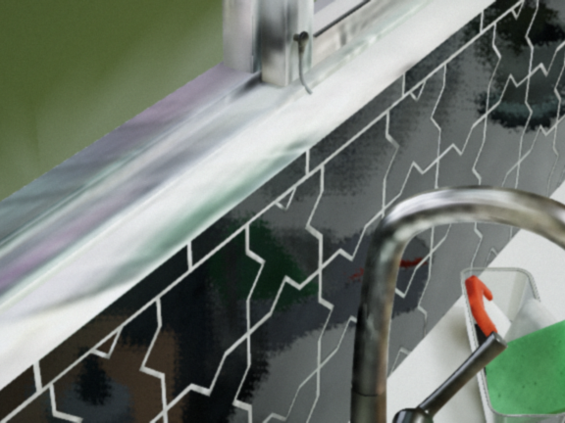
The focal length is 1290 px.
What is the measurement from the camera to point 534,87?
1.39 meters

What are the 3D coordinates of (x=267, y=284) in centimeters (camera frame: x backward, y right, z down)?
(-99.0, -1.2, 5.6)

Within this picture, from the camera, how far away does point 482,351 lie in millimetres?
1093

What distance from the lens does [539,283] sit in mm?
1412

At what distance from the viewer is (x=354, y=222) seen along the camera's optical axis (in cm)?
109.5

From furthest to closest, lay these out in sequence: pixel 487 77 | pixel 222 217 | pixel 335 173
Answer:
pixel 487 77 → pixel 335 173 → pixel 222 217

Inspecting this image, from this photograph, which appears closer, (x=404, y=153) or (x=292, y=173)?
(x=292, y=173)

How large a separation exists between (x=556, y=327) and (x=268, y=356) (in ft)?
0.91

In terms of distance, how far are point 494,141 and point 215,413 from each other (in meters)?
0.50

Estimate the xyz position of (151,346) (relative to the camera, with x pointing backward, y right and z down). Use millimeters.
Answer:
(-870, -88, 91)

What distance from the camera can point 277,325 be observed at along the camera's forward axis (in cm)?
102.5

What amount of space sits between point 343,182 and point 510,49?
1.090 feet

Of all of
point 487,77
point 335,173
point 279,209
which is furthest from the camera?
point 487,77

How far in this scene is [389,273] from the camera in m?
0.93

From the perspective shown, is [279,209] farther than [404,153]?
No

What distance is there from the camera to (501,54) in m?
1.28

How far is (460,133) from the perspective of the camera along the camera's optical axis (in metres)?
1.25

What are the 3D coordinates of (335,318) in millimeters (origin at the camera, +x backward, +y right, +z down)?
(-1121, 46, 93)

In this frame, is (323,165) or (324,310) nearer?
(323,165)

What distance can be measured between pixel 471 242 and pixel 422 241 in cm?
13.9

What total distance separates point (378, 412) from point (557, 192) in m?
0.66

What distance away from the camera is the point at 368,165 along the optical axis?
42.73 inches

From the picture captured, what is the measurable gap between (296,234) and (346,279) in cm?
12.4
